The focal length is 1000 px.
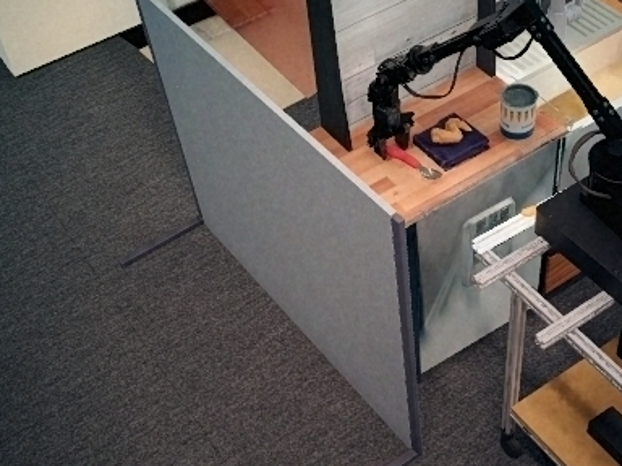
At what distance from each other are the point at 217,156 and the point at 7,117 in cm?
100.6

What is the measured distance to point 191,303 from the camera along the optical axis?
2279 mm

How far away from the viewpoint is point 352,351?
1.96 m

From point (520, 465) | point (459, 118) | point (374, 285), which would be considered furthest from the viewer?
point (520, 465)

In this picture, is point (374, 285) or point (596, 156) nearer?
point (596, 156)

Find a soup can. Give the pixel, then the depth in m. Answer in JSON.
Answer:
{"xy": [511, 123], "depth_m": 1.752}

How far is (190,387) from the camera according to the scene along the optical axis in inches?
83.64

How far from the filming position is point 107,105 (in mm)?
2788

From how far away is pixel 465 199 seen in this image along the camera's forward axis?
1.76 m

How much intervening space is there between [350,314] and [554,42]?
2.158ft

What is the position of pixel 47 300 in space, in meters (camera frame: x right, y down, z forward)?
(-0.607, 0.155, 2.328)

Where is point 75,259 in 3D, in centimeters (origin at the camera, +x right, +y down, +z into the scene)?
(-56.2, 6.4, 240.6)

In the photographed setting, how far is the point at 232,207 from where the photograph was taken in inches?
84.94

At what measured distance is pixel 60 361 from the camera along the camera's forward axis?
2204 mm

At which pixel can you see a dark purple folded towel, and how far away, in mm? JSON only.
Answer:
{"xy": [455, 152], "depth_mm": 1748}

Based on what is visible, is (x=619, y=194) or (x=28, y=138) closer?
(x=619, y=194)

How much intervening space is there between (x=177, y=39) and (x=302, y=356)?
721mm

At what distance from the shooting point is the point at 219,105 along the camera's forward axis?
6.137 feet

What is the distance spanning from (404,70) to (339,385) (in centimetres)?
77.0
